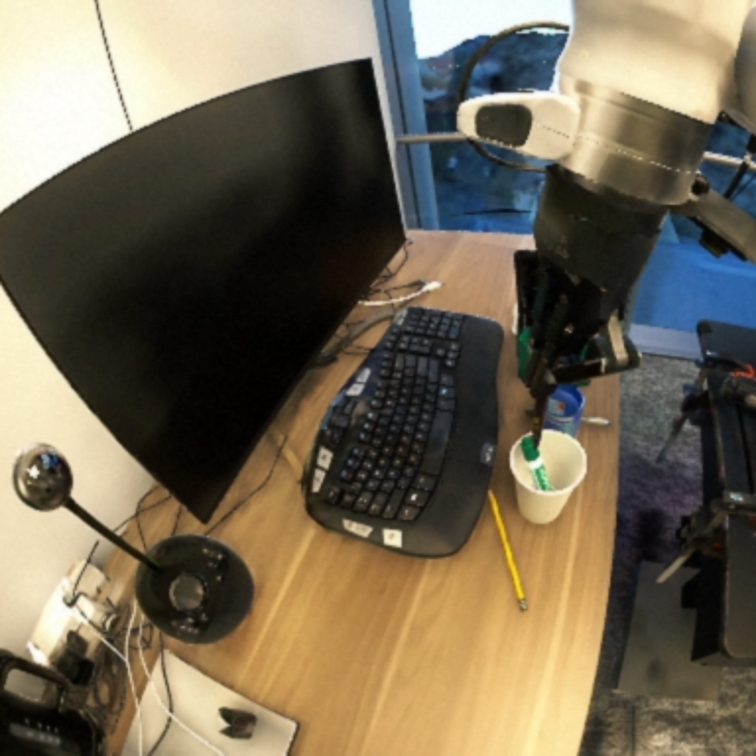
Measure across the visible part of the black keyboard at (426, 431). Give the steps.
True size ≈ 25.5 cm
Edges: (328, 407), (495, 449)
Size in the image = √((495 - 328)² + (449 - 407)²) = 172 px
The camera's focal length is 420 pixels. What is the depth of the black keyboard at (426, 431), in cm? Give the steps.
Distance = focal length · true size / size in the image = 420 · 25.5 / 172 = 62.3 cm
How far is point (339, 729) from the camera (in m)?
0.346
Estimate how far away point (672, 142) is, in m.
0.147
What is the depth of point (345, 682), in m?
0.388
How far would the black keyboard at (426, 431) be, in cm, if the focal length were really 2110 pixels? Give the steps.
Distance = focal length · true size / size in the image = 2110 · 25.5 / 172 = 312.8 cm
